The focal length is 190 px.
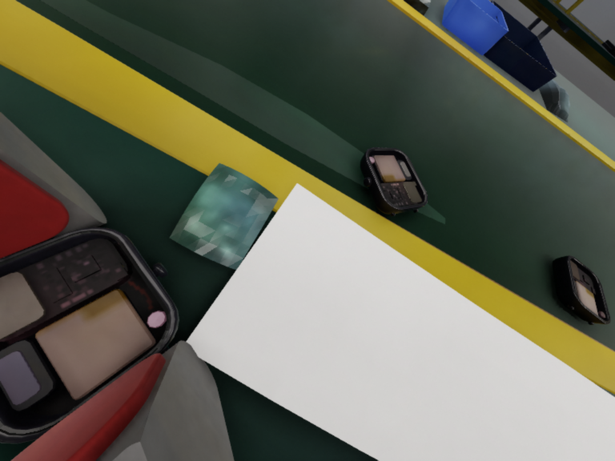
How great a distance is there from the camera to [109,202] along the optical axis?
73mm

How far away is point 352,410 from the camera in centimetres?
6.7

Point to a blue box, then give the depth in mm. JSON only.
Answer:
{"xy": [478, 23], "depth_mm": 289}

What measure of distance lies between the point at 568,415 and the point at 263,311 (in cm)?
17.4

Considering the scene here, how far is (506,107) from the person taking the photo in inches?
10.59

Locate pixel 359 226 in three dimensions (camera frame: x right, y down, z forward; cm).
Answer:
(2.9, -0.2, 10.4)

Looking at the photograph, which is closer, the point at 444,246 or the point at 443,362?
the point at 443,362

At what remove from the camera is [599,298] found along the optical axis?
147mm

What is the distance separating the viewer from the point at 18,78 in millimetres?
78

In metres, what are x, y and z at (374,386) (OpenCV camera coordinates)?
(0.026, 0.060, 0.073)

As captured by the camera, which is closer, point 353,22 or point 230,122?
point 230,122

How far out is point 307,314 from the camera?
7.6cm

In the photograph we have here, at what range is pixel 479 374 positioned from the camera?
0.093 meters

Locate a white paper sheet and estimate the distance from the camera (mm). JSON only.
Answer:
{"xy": [296, 316], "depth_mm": 75}

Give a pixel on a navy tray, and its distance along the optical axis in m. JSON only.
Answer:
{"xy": [531, 62], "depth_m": 0.306}

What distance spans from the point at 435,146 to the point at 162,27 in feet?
0.704

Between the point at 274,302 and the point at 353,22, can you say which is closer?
the point at 274,302

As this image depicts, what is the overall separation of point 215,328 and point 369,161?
11.4 cm

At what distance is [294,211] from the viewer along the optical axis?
0.094m

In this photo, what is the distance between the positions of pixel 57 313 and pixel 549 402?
21.3cm
